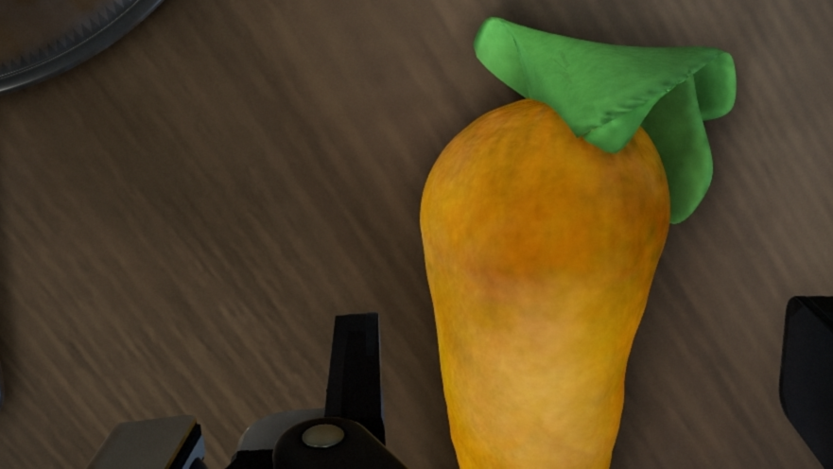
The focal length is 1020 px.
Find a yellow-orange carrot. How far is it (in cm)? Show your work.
Location: (570, 179)
Opposite edges: (421, 201), (652, 280)
Apparent span = sqrt((652 - 421)**2 + (280 - 201)**2) = 244 px
Actual span ~ 4.1 cm
Distance from the camera = focal length * actual span / apparent span = 1020 * 4.1 / 244 = 17.1 cm
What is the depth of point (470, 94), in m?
0.192
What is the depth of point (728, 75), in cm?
17.9
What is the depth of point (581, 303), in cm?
16.2
